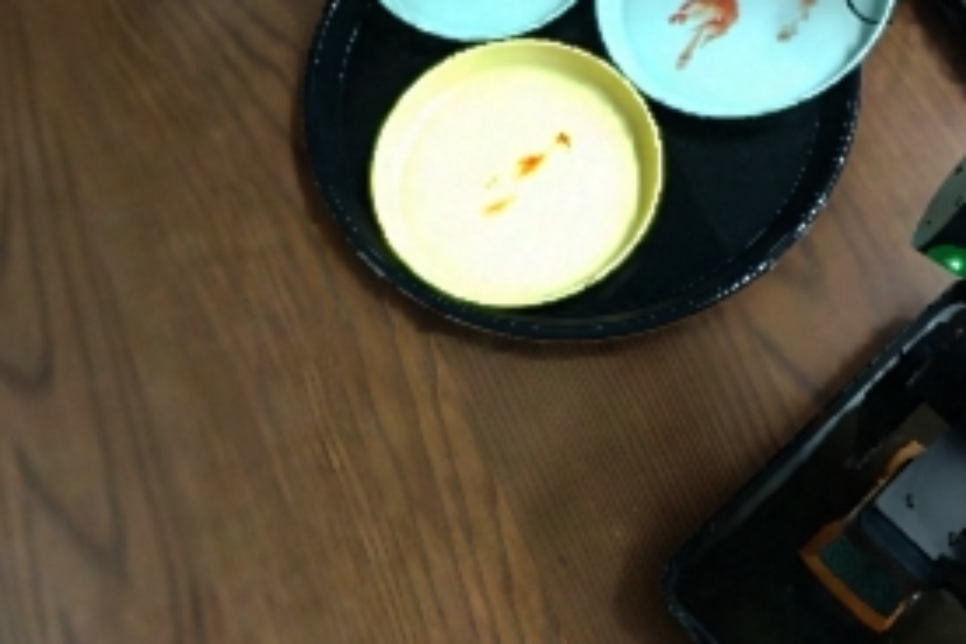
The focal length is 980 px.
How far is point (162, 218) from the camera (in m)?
0.68
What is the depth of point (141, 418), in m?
0.64
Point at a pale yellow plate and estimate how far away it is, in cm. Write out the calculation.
Pixel: (509, 145)
Edge pixels: (375, 171), (661, 171)
Span in pixels = 661 − 375 = 286 px
Physical span ≈ 18.5 cm
Distance = focal length × physical span / span in pixels = 980 × 18.5 / 286 = 63.4 cm
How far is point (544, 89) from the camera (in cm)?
65.6
